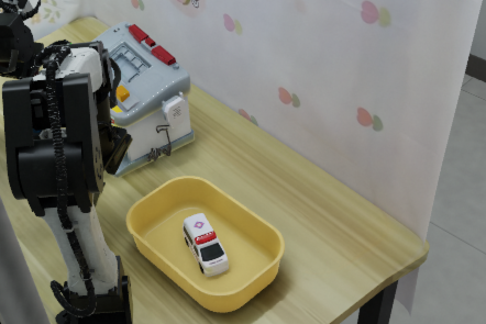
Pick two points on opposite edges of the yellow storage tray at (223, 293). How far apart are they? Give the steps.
Physical span: about 16.5 cm
Opposite edges: (171, 278), (238, 201)
Apparent span = sqrt((238 - 171)^2 + (278 - 201)^2) = 102 px
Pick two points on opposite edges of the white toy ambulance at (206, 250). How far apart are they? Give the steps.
Physical span: about 10.3 cm
Opposite edges: (189, 216), (218, 273)
Apparent span = sqrt((218 - 189)^2 + (273 - 216)^2) = 64 px
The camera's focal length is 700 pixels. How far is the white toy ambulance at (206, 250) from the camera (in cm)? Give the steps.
Depth = focal length * physical span / apparent span = 700 * 10.3 / 64 = 112.7 cm
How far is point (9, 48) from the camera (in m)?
1.058
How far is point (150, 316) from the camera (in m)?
1.047
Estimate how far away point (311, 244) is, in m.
1.108
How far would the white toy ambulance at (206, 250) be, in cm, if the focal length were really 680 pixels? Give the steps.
Depth = focal length * physical span / apparent span = 680 * 10.3 / 64 = 109.4 cm
